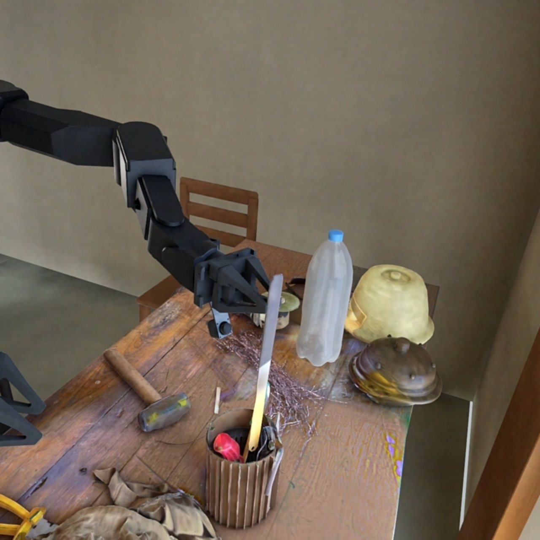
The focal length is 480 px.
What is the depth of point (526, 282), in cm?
166.7
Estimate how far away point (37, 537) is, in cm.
68.8
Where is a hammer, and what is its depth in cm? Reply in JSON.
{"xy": [154, 414], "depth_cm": 90.5}
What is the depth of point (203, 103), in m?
2.188
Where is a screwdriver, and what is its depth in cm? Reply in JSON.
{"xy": [231, 449], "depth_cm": 69.3}
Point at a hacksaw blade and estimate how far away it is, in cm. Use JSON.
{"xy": [273, 300], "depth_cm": 61.6}
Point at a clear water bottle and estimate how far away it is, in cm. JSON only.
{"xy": [328, 322], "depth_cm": 106.1}
